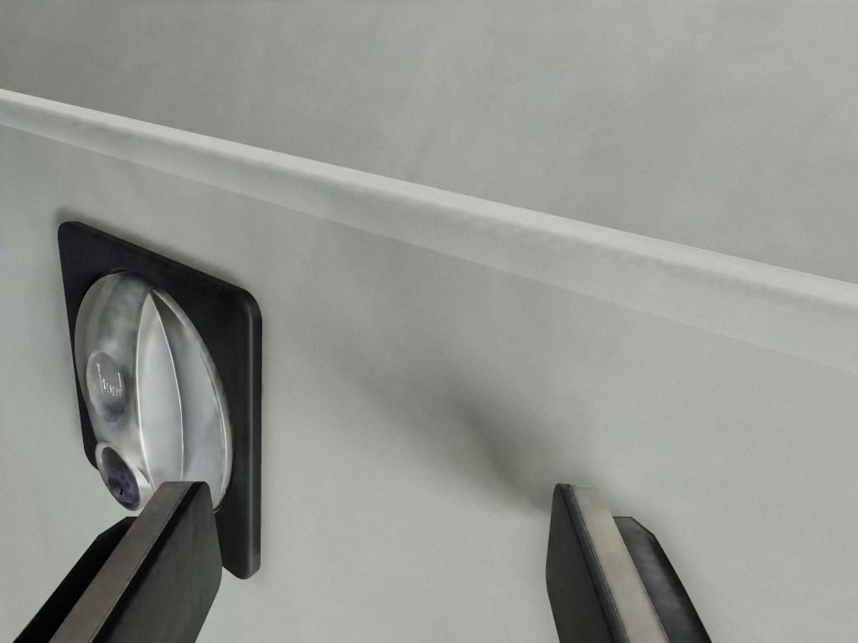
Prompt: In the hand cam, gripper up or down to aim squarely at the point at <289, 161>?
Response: up

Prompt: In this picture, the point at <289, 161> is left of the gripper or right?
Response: left

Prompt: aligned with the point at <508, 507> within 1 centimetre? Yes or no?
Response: no

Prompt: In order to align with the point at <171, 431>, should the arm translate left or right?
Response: left

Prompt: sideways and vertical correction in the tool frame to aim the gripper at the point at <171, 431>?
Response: 6.4 centimetres left / 1.9 centimetres down

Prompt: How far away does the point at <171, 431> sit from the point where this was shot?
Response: 16.5 centimetres

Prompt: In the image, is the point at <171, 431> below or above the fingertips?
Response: above

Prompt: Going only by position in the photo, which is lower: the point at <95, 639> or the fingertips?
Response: the point at <95, 639>

